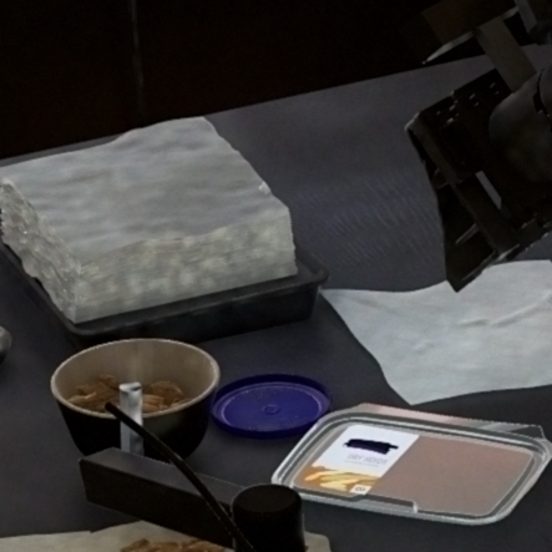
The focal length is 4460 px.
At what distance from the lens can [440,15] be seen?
272.8cm

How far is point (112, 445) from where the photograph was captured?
298.8 cm

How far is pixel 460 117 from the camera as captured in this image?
2744 mm

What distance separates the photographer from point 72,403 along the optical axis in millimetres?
3014

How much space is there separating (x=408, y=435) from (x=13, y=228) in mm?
391

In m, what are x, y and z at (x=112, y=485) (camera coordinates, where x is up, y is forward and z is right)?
(-0.104, 2.210, -0.081)

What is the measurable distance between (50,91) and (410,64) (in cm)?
36.9

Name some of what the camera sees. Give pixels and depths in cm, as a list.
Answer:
- purple lid (288, 405): 310.3 cm
- transparent lid (457, 491): 297.3 cm

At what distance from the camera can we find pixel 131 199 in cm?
321.8

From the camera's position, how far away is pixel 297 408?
10.166 ft

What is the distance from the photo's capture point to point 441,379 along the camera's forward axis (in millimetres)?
3125

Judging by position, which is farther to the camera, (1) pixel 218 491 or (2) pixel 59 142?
(2) pixel 59 142

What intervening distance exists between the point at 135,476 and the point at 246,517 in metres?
0.119

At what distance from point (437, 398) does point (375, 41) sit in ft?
3.836

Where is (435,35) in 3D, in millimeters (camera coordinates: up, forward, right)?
(146, 2720, 97)

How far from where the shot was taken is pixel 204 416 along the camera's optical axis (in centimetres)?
300.5
